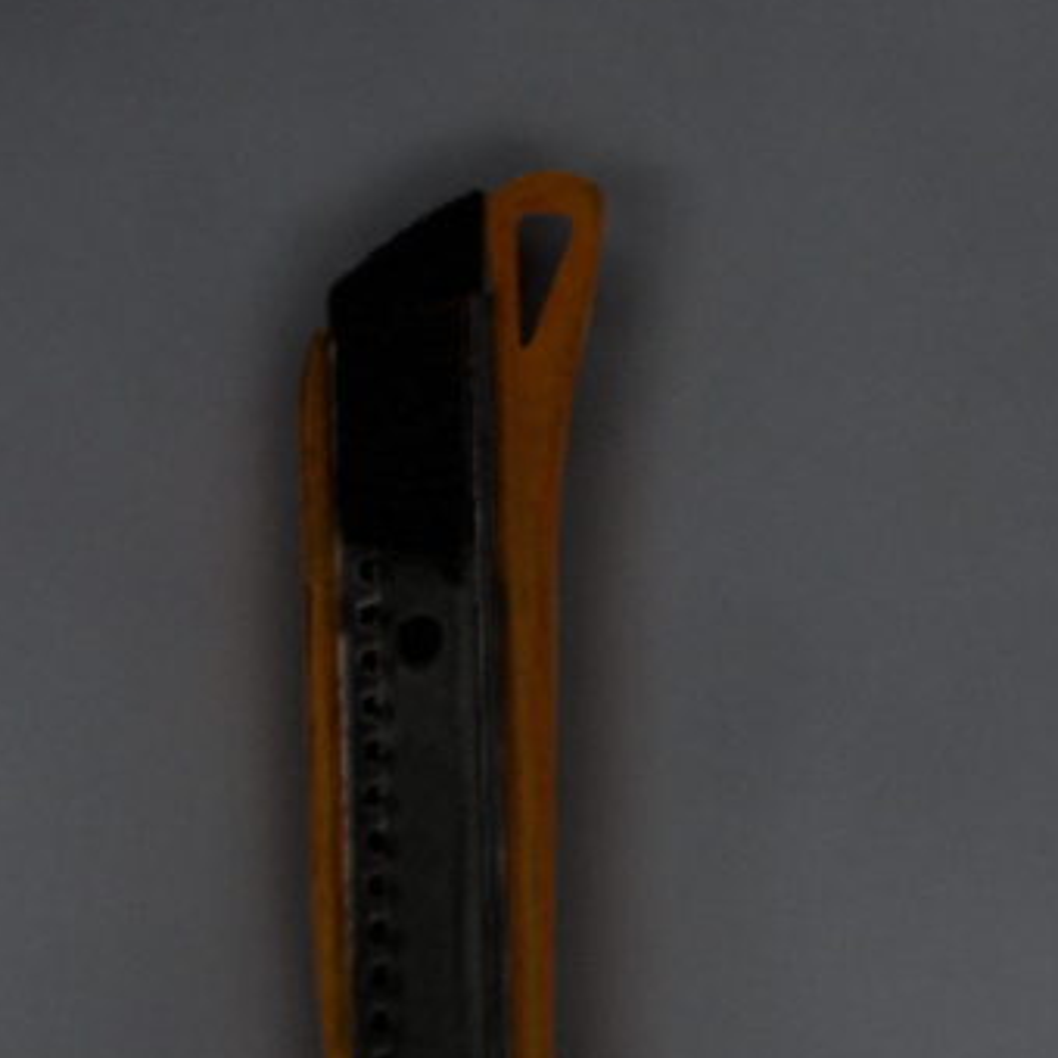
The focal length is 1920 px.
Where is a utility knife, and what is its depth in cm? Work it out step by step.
Location: (387, 611)
Edge pixels: (305, 654), (556, 663)
Apparent size = √((556 − 305)² + (663 − 654)²) = 251 px
Actual size ≈ 3.0 cm
Distance = focal length × actual size / apparent size = 1920 × 3.0 / 251 = 22.9 cm
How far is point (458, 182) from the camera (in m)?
0.24
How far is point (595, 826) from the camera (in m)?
0.24
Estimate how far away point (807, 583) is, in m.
0.24
